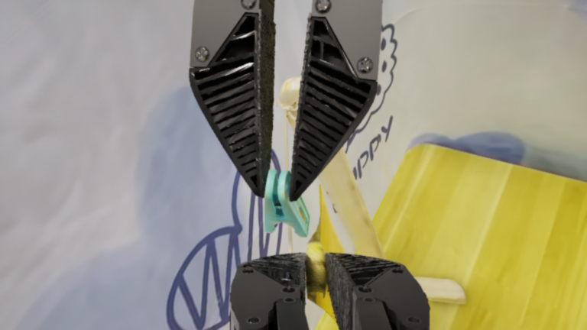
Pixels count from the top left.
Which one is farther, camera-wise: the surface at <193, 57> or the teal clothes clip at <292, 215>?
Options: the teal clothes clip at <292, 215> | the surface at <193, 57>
the teal clothes clip at <292, 215>
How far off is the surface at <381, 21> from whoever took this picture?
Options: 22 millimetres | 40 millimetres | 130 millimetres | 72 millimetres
130 millimetres
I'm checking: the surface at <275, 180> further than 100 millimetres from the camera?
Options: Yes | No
Yes
